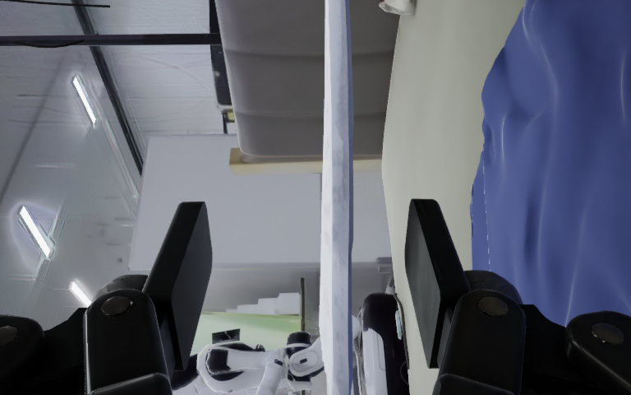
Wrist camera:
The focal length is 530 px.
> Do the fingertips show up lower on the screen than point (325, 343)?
No.
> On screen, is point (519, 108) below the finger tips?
No.
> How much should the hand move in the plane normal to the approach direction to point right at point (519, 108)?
You'd move 16.5 cm right and 8.0 cm down.
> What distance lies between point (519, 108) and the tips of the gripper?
Close to 33.7 cm.
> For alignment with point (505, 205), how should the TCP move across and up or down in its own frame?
It's 15.5 cm right and 14.9 cm down.
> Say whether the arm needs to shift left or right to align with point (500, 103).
Right, no doubt.
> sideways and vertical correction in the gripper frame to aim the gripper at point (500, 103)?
Move 16.1 cm right and 8.9 cm down.
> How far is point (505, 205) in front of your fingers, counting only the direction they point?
Roughly 24.5 cm ahead of the tips.
